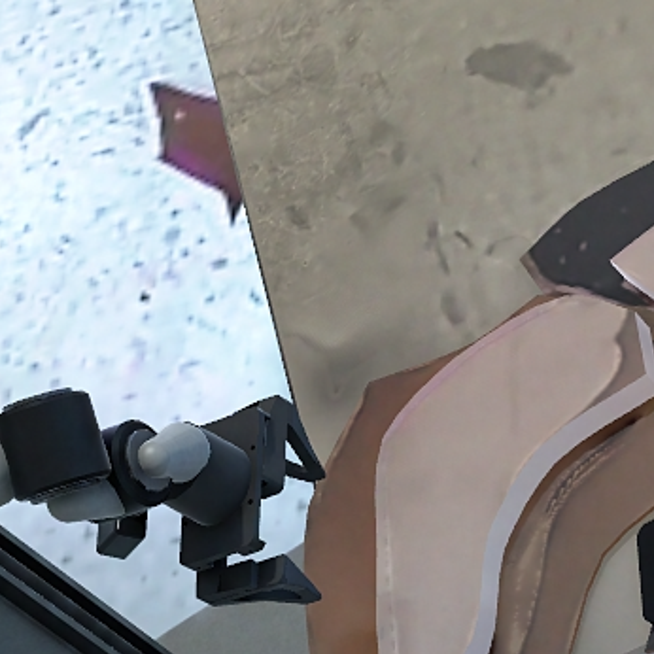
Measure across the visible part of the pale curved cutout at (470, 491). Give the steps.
True span ~ 28.8 cm
Opposite edges: (377, 634), (596, 298)
Span in pixels = sqrt((596 - 377)**2 + (634 - 298)**2) = 401 px
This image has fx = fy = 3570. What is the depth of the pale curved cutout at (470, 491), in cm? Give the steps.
Distance from the camera = focal length * true span / span in pixels = 3570 * 28.8 / 401 = 256.4 cm
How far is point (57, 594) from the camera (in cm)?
316.6
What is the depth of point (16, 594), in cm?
307.8
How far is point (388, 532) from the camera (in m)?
2.556
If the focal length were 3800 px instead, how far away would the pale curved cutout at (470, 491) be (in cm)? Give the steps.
Distance from the camera = focal length * true span / span in pixels = 3800 * 28.8 / 401 = 272.9 cm
